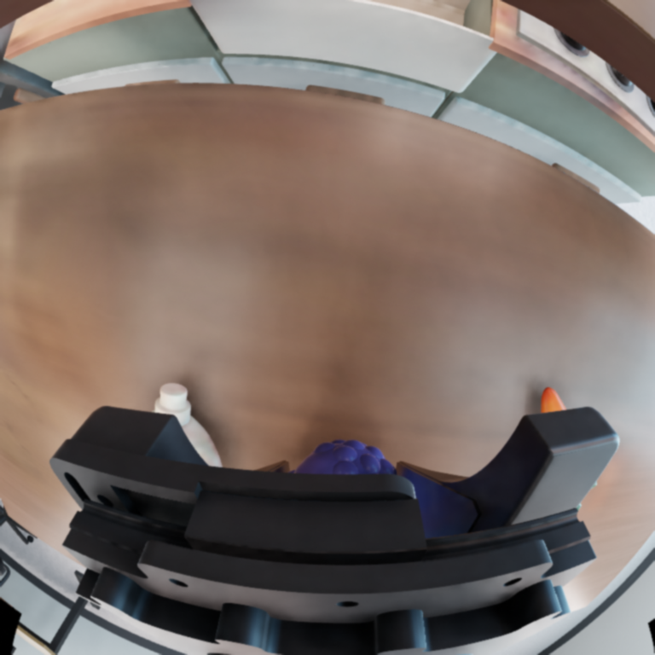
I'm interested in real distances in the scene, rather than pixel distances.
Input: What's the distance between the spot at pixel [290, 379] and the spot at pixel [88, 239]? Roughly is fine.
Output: about 5 inches
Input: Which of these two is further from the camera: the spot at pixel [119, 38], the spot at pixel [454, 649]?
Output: the spot at pixel [119, 38]
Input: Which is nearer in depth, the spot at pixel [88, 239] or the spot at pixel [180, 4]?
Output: the spot at pixel [88, 239]
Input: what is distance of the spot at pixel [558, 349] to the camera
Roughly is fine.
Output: about 6 inches
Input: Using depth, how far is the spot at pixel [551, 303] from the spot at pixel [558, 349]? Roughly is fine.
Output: about 1 inch
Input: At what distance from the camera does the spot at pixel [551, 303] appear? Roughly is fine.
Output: about 6 inches
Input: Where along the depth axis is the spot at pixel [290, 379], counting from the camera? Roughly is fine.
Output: about 6 inches
